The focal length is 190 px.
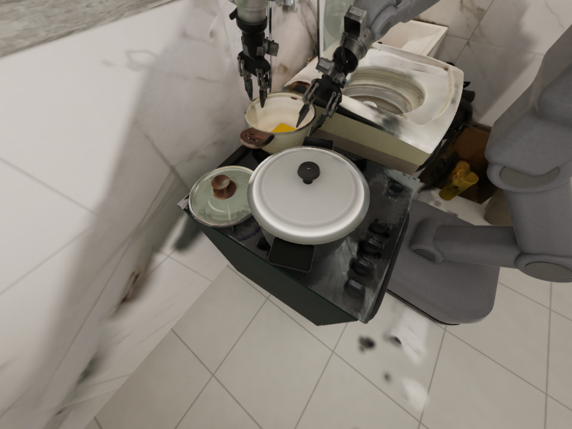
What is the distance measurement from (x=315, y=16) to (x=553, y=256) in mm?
1202

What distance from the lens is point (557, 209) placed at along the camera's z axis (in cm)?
54.9

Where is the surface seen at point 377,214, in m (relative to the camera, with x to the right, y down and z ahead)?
(0.256, 0.001, 0.534)

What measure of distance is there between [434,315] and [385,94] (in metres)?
1.146

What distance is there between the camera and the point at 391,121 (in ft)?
1.989

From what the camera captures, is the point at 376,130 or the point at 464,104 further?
the point at 464,104

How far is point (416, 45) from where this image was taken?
1.012 m

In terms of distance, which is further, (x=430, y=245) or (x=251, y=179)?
(x=430, y=245)

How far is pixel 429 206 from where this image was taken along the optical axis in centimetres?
116.3

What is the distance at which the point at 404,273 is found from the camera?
3.175 ft

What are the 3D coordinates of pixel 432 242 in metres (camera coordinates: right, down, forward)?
(0.726, 0.137, 0.950)

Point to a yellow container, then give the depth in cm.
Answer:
(467,180), 138.0 cm

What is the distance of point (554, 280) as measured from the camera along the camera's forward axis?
681 millimetres

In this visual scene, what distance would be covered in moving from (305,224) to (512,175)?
65.8 centimetres

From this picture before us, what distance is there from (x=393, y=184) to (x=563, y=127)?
0.338 m

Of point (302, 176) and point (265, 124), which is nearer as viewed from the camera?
point (302, 176)

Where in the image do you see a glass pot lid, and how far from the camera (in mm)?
(213, 205), 483 mm

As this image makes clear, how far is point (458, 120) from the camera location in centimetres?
116.9

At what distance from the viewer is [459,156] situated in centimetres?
131.6
